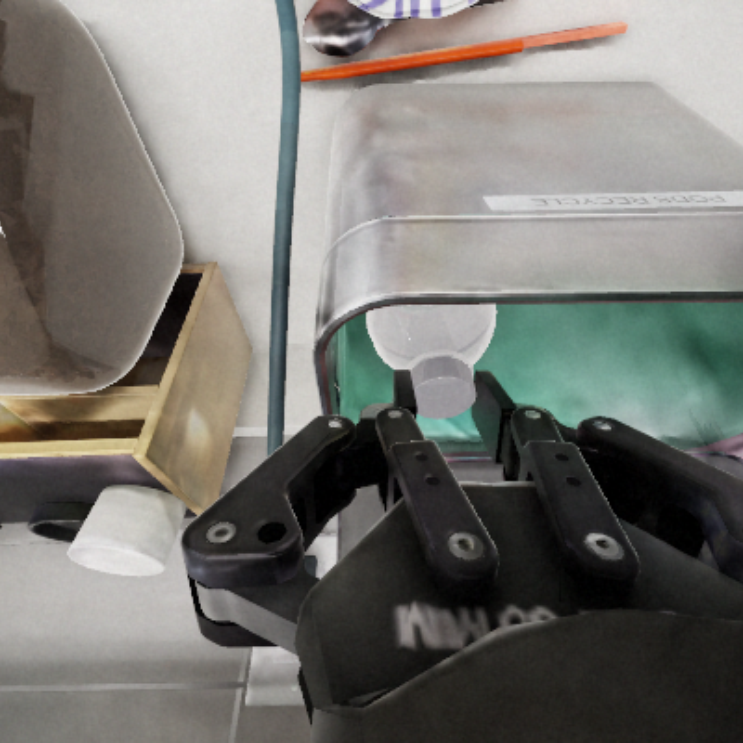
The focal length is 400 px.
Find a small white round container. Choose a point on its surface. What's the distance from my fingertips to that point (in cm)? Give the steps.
Where the fingertips would meet: pixel (440, 390), depth ≈ 17.2 cm
Small white round container: pixel (129, 521), depth ≈ 26.7 cm
Ahead = object depth - fingertip depth = 26.7 - 17.2 = 9.5 cm
Right of the fingertips ≈ -19.1 cm
Down from the fingertips ≈ 9.2 cm
Total distance = sqrt(ahead^2 + right^2 + down^2) = sqrt(9.5^2 + (-19.1)^2 + 9.2^2) = 23.2 cm
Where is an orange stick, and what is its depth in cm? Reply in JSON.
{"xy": [487, 51], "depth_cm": 23.9}
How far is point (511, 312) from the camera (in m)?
0.315
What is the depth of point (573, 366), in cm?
28.3
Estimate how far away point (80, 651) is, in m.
0.304
